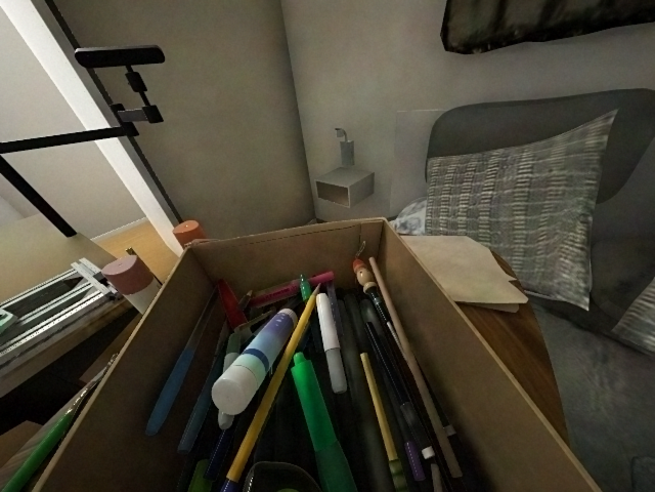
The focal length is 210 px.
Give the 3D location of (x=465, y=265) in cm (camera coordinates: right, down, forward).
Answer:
(19.2, 2.8, 29.7)

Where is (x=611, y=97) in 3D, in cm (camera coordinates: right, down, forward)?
(81.4, -42.4, 61.0)

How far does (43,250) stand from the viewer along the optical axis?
0.80 metres

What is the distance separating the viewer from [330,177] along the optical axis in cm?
151.4

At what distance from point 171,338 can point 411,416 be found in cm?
17.9

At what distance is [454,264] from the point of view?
0.30m

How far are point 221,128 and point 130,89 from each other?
16.48 inches

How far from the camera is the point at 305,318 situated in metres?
0.18

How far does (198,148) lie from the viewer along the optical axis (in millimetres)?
1251

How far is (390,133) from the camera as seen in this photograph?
1300 mm

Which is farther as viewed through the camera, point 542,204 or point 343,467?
point 542,204

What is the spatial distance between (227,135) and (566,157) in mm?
1561

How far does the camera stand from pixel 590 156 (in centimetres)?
53.6

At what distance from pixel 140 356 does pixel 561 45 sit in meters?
1.37

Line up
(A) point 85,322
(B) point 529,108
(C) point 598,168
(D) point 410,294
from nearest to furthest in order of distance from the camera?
(D) point 410,294, (A) point 85,322, (C) point 598,168, (B) point 529,108

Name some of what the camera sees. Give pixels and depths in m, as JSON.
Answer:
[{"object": "green highlighter", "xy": [317, 413], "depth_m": 0.131}, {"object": "wooden pencil", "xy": [454, 465], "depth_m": 0.112}, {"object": "glue stick", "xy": [274, 330], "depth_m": 0.165}, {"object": "yellow pencil", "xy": [253, 429], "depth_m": 0.124}, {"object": "grey patterned pillow", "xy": [544, 178], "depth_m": 0.577}]

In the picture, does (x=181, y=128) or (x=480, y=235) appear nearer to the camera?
(x=480, y=235)

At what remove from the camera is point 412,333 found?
18.9cm
